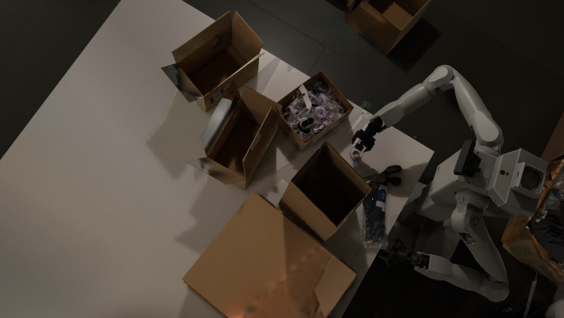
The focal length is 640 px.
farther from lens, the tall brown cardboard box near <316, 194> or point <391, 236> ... Point <391, 236>
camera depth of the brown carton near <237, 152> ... 11.9 ft
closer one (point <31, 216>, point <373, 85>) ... Point <31, 216>
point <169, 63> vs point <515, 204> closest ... Point <515, 204>
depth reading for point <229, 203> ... 11.7 ft
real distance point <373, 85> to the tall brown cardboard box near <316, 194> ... 4.8 ft
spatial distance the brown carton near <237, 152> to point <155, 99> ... 1.8 ft
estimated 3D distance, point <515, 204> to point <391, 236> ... 4.8 ft
